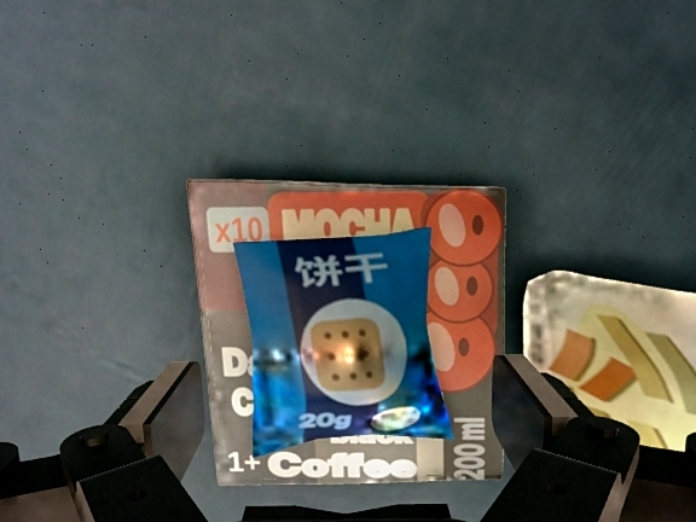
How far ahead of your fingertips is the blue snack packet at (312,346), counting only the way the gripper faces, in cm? 4.3 cm.
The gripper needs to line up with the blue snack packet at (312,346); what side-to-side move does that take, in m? Left: 0.012 m.
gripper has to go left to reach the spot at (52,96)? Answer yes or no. Yes.
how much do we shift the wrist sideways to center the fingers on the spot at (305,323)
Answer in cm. Left: 1.5 cm.
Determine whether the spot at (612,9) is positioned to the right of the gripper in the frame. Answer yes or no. Yes.
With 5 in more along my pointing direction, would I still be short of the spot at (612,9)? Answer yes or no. No.
